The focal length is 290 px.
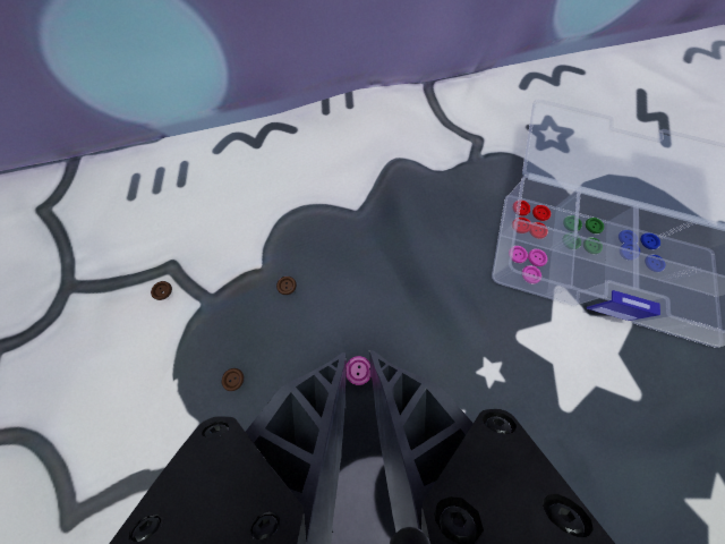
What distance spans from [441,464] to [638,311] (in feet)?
0.506

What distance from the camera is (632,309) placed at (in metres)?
0.149

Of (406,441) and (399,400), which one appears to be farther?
(399,400)

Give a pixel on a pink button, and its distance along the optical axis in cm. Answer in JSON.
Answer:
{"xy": [365, 368], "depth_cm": 12.0}

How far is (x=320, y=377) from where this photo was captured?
8.8cm

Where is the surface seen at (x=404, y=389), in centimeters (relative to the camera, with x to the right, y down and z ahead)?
(1.3, 3.7, 9.1)

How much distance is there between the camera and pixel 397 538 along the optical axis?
25mm

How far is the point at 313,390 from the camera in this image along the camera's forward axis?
0.091m

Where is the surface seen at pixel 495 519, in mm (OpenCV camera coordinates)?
(18, 33, 38)

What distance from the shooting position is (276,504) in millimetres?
40

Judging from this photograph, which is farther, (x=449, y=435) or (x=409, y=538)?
(x=449, y=435)

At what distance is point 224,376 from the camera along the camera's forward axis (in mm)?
150

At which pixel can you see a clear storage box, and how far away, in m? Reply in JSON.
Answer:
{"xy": [655, 192], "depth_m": 0.173}

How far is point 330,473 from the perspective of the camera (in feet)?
0.211

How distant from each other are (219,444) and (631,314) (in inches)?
7.81

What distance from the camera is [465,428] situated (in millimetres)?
62

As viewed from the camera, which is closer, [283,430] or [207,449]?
[207,449]

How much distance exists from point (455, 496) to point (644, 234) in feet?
0.724
